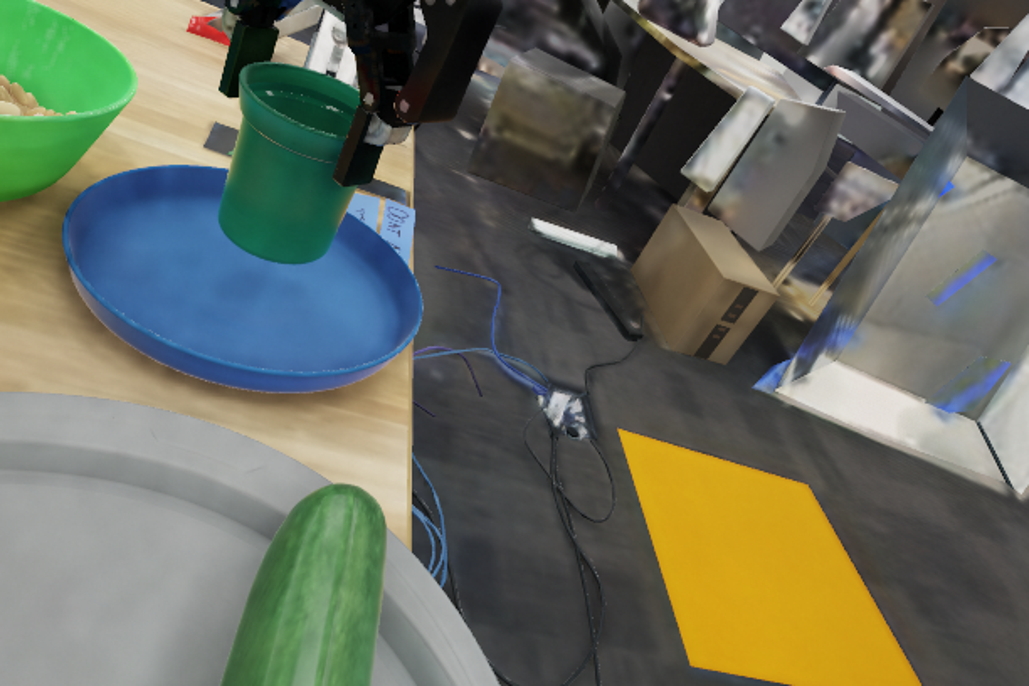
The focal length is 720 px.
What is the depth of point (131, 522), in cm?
26.1
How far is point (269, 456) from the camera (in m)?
0.297
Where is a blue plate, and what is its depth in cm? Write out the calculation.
Pixel: (212, 313)
Opposite edges: (64, 220), (408, 344)
Size in pixels = √((408 - 64)² + (344 - 220)²) = 366 px
True size ≈ 18.2 cm
Depth = focal length × true size / size in pixels = 720 × 18.2 / 366 = 35.8 cm
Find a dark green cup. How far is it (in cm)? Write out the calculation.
Pixel: (268, 212)
Opposite edges: (277, 263), (307, 69)
Size in pixels = √((307 - 277)² + (263 - 69)²) = 196 px
True size ≈ 10.3 cm
Depth = focal length × true size / size in pixels = 720 × 10.3 / 196 = 37.8 cm
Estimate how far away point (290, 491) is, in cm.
28.9
